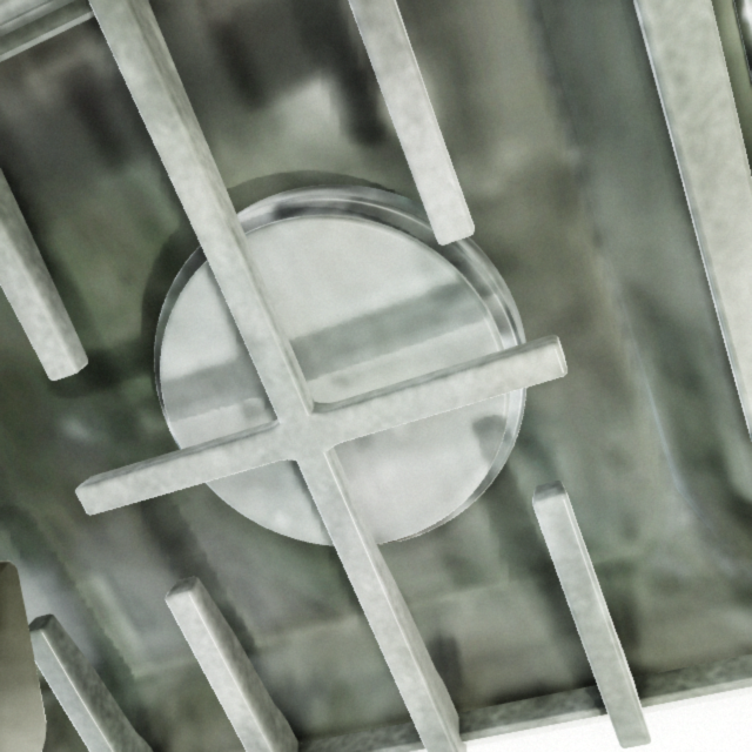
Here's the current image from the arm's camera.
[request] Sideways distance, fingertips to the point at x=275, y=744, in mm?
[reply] 41 to the left
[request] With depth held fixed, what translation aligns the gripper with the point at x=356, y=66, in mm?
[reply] 12 to the left, 48 up
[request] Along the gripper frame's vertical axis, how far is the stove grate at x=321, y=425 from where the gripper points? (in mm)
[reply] 45 down
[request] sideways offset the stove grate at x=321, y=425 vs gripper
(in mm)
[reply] 22 to the left
